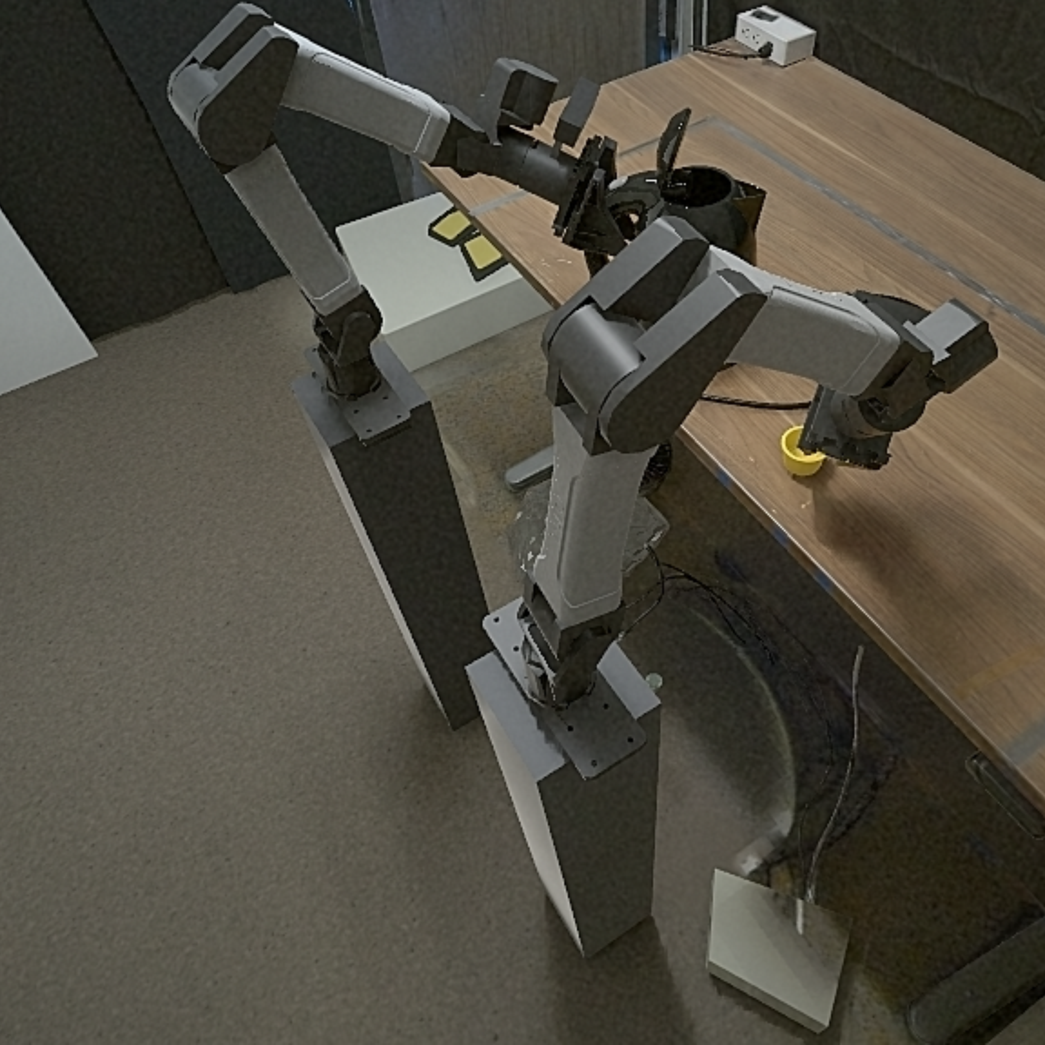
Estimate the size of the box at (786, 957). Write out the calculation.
Physical size ≈ 21.5 cm
Edge pixels: (707, 929), (839, 977)
Size in the image = sqrt((839 - 707)^2 + (977 - 929)^2) = 140 px
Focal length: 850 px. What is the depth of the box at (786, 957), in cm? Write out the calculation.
Distance = focal length * physical size / size in the image = 850 * 21.5 / 140 = 130.5 cm
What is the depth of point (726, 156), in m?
1.367
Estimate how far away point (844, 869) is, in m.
1.527
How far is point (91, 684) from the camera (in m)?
1.855
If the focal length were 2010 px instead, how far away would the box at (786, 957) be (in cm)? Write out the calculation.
Distance = focal length * physical size / size in the image = 2010 * 21.5 / 140 = 308.7 cm
